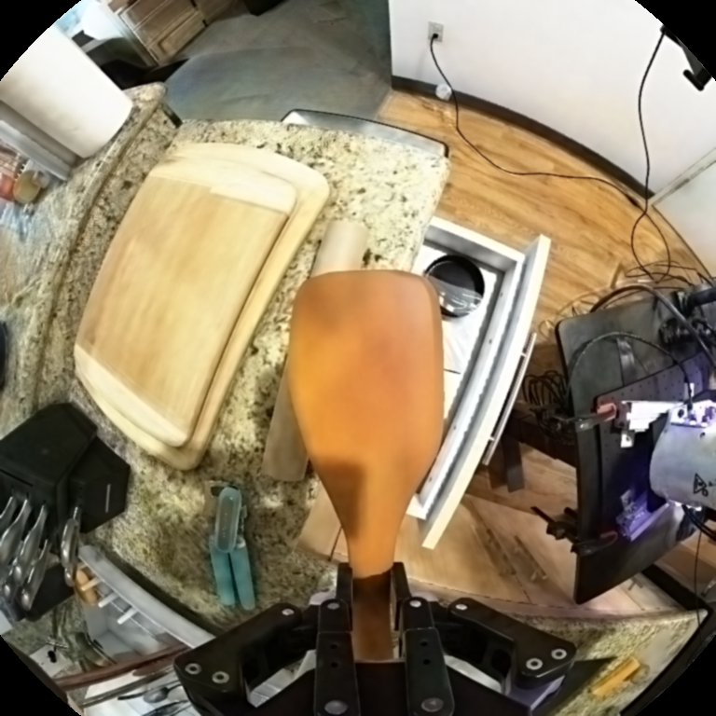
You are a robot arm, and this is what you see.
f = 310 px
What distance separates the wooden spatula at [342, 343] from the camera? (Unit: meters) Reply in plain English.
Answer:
The wooden spatula at [342, 343] sits about 0.145m away.
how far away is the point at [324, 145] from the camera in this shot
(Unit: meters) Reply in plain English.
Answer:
0.363m.
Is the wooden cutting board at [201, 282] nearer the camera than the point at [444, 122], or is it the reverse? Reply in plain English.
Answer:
The wooden cutting board at [201, 282], I think.
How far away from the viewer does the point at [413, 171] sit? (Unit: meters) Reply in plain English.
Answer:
Approximately 0.348m.
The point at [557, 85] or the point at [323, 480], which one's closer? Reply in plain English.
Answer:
It looks like the point at [323, 480] is nearer.
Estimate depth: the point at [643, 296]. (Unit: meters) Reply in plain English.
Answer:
I'd estimate 1.066m.
